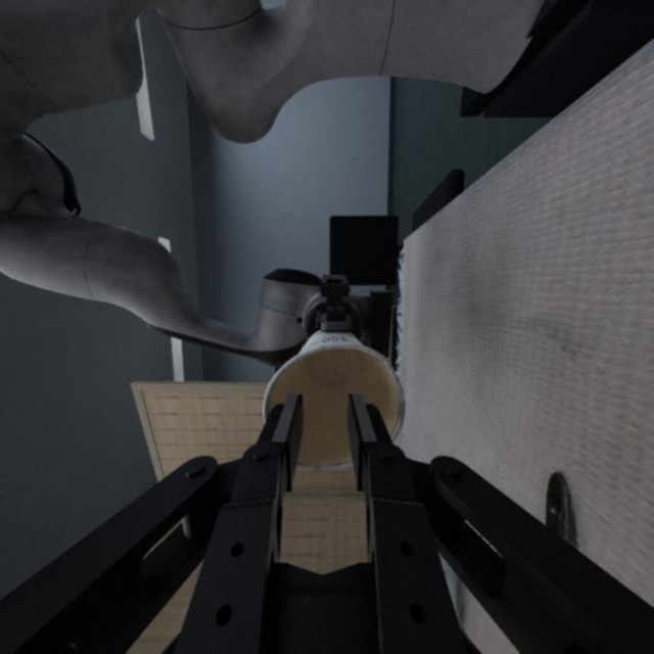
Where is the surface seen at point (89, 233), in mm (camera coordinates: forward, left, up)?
(289, 297, 117)

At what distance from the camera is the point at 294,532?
767 millimetres

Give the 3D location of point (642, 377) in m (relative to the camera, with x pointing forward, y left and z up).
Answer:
(0.165, -0.225, -0.036)

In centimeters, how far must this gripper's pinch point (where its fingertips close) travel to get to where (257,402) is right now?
80.7

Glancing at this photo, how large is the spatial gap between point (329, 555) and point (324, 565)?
0.112ft

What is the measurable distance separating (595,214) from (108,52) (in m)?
0.473

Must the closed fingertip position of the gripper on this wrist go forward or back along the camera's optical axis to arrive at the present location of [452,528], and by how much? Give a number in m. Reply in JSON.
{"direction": "back", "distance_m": 0.047}

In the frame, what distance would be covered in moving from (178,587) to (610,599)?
0.096 metres

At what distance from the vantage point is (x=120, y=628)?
0.050 m

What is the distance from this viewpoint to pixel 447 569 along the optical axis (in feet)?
1.265

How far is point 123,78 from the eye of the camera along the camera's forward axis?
0.248m

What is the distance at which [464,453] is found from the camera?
381 mm

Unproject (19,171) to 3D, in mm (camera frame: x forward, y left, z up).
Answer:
(263, 350, 177)

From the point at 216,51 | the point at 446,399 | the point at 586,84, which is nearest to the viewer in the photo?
the point at 216,51

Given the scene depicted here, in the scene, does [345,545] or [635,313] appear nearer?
[635,313]

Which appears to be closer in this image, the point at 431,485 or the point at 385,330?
the point at 431,485

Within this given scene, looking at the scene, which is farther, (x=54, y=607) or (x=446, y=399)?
(x=446, y=399)

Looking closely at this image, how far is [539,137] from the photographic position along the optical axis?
243 millimetres

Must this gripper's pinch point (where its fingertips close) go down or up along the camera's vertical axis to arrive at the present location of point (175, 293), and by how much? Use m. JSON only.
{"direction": "up", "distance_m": 0.095}

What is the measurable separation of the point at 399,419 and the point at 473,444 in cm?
32.9

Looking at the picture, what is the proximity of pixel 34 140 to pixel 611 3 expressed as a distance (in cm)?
64.1

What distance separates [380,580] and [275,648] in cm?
2.0

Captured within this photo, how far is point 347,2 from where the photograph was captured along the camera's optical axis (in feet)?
0.725

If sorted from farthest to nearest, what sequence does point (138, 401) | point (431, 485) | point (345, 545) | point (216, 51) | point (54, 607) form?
point (138, 401) > point (345, 545) > point (216, 51) > point (431, 485) > point (54, 607)

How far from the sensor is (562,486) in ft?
0.706

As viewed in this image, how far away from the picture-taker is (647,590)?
0.162 meters

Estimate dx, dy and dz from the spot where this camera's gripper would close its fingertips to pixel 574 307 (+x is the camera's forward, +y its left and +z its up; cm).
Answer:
(9.5, -22.6, 6.3)
